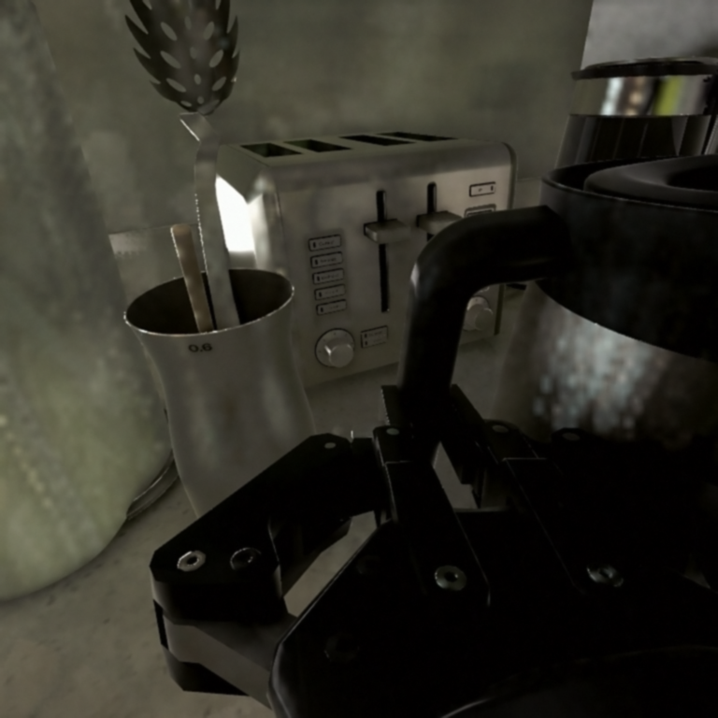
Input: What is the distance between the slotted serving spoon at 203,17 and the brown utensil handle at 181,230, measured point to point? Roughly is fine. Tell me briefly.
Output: Approximately 8 in.
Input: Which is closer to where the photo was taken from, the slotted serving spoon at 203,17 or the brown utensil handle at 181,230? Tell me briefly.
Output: It's the brown utensil handle.
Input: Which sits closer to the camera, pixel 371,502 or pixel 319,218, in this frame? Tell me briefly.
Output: Pixel 371,502 is nearer.
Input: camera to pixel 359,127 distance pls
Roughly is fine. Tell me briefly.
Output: Roughly 24 in.
